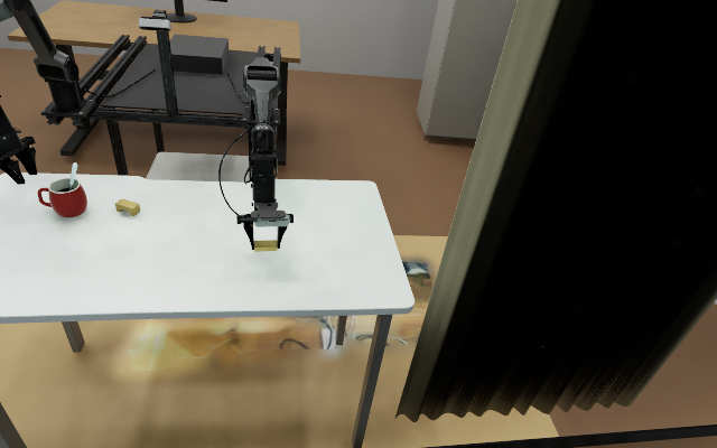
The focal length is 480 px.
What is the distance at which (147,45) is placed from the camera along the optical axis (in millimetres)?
2131

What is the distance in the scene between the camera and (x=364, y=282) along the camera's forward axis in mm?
1274

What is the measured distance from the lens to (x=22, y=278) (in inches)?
45.25

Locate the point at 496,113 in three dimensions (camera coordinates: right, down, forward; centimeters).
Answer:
(26.9, -21.5, 92.6)

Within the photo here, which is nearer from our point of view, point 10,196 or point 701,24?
point 701,24

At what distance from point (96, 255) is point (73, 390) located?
83.7cm

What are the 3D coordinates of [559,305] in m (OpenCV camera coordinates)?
(0.545, 0.220, 1.291)

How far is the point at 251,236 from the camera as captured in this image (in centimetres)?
123.6

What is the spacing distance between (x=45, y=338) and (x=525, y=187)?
1.94 metres

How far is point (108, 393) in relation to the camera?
1.77 metres

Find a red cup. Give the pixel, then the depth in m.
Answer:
(58, 196), 1.291 m

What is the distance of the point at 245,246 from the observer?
1.33 meters

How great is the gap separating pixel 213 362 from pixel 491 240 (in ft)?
4.32

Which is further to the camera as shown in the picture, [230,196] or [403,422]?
[403,422]

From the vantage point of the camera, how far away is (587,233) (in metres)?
1.15

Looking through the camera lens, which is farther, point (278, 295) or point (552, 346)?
point (552, 346)

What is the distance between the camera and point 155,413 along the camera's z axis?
1.73m

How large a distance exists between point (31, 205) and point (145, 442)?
876mm
